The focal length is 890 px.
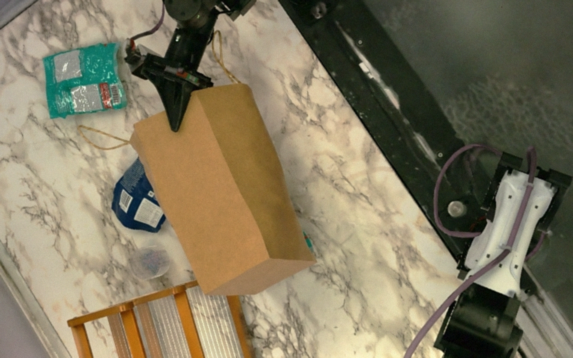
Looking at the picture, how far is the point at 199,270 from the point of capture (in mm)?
1334

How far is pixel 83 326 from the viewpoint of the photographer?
54.10 inches

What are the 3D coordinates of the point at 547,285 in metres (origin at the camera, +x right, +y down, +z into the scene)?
(0.444, 0.181, 1.516)

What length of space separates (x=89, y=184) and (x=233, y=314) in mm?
371

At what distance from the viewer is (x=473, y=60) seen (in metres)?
1.542

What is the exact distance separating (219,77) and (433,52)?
0.390 metres

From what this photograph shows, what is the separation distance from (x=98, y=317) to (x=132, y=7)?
62.2 cm

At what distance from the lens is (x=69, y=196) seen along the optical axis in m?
1.694

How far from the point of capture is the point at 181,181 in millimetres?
1368

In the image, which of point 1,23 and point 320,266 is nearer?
point 320,266

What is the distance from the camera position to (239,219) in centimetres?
131.7

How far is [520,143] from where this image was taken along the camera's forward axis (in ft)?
5.007

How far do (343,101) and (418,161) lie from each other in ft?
0.561

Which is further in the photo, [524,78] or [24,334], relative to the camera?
[24,334]

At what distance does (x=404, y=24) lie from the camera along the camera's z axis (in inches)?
61.67

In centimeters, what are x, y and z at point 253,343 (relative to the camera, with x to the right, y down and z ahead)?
(-6.0, 29.9, 161.9)

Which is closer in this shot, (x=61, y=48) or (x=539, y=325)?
(x=539, y=325)
